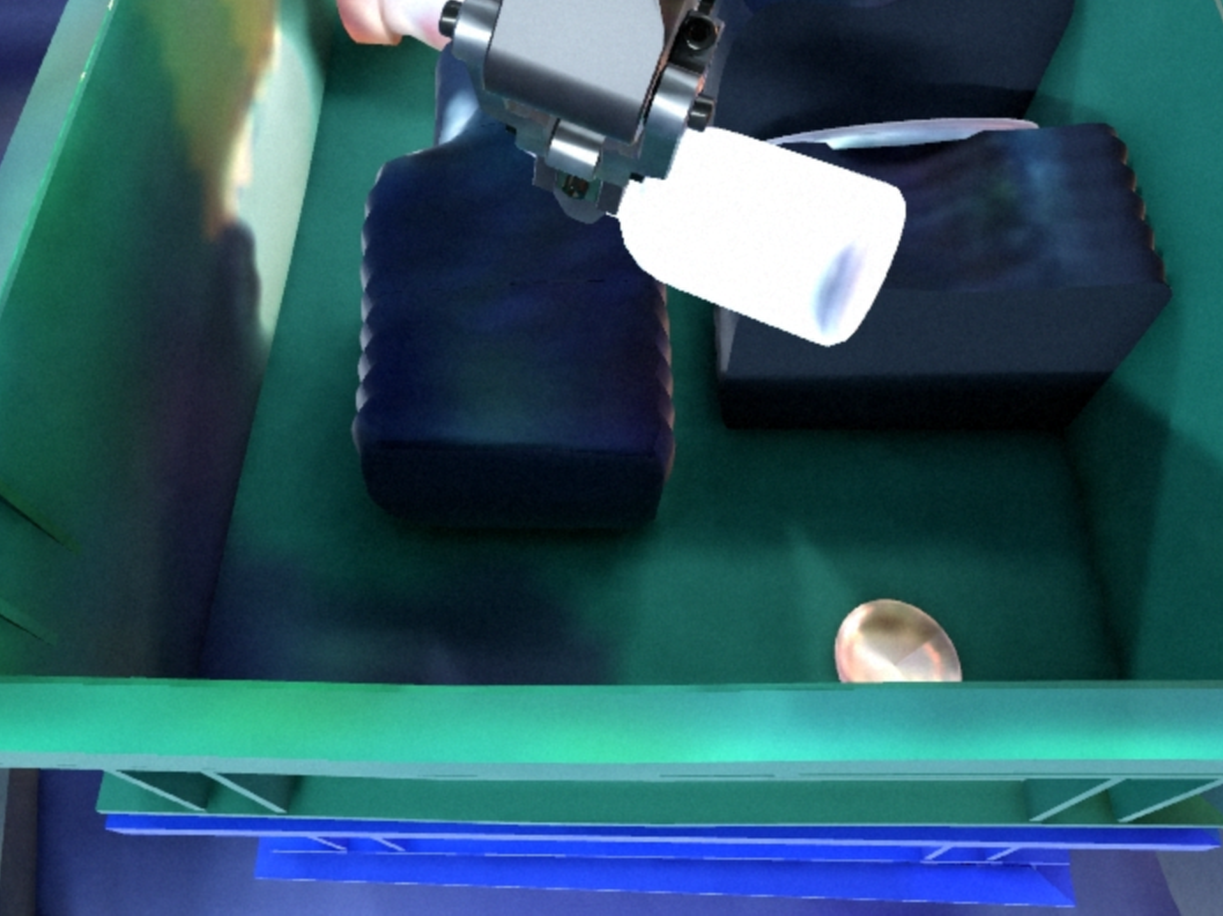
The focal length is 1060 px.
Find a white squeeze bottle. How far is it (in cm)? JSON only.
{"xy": [795, 245], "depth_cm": 23.1}
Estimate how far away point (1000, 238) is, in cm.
39.0
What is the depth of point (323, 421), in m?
0.49
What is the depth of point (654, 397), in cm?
38.7
